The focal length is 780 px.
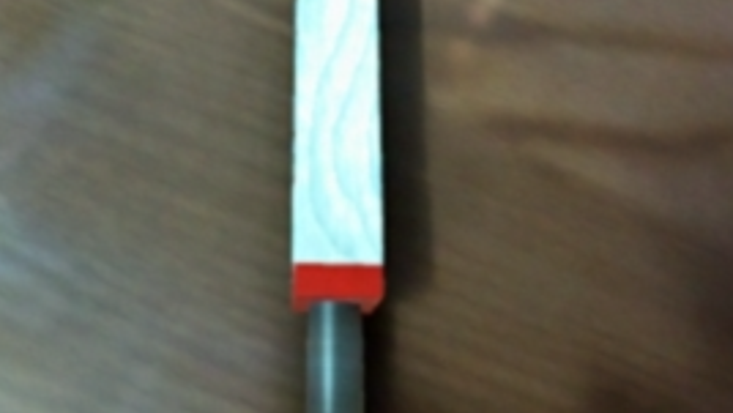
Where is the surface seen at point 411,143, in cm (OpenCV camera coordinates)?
(0.9, -1.4, 17.0)

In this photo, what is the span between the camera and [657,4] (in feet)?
0.609

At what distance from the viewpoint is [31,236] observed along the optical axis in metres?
0.156

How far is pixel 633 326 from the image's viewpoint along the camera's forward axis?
16.4 centimetres

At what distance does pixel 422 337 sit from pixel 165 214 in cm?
5.8

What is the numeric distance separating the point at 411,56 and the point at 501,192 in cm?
3.6

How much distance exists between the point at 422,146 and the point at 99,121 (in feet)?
0.229

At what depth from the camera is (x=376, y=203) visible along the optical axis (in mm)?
144

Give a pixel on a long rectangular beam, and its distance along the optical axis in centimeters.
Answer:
[326,288], 13.9 centimeters

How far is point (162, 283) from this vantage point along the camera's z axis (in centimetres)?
15.7

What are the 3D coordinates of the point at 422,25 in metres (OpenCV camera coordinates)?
(0.012, -0.041, 0.178)

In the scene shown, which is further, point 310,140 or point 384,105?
point 384,105

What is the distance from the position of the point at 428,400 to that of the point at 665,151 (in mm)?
75

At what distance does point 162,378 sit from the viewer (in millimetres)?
152

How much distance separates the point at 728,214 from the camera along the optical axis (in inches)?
6.81

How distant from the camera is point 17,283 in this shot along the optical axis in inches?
6.04
